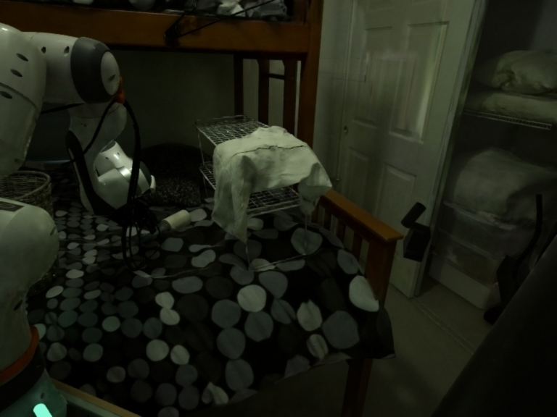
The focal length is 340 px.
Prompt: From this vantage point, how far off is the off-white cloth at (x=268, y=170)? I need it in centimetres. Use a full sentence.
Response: The image puts the off-white cloth at (x=268, y=170) at a depth of 97.1cm.

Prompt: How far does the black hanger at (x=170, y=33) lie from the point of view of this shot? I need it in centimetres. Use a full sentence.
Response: The camera is separated from the black hanger at (x=170, y=33) by 104.9cm.

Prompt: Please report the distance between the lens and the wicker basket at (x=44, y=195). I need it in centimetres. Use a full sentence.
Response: The range from the camera to the wicker basket at (x=44, y=195) is 83.9cm.

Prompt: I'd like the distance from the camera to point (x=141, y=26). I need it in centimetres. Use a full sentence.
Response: The distance between the lens and point (x=141, y=26) is 102.6cm.

